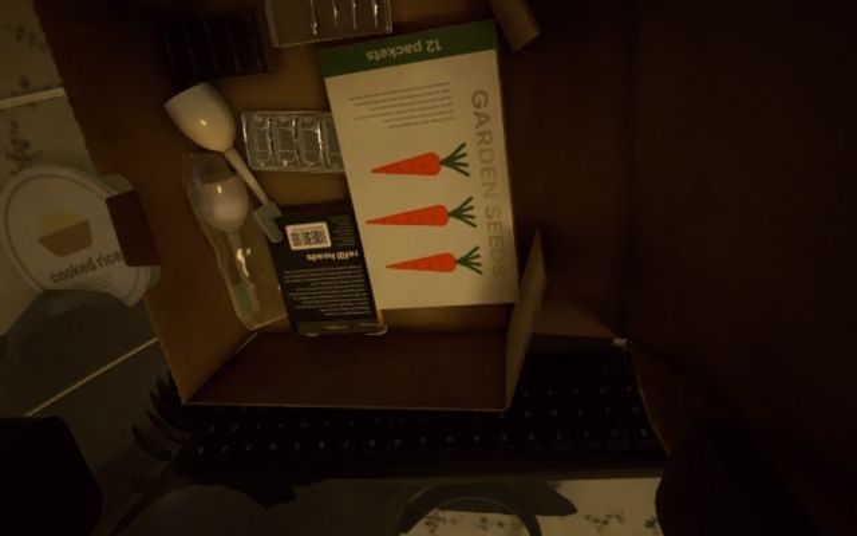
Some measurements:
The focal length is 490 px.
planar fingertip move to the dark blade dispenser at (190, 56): Left: 6.3 inches, up: 0.5 inches.
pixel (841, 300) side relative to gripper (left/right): Right.
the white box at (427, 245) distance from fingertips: 10.7 inches.
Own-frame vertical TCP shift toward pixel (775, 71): Up.
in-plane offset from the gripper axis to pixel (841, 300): Right: 7.4 inches, down: 2.4 inches.
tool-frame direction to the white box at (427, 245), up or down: Down.
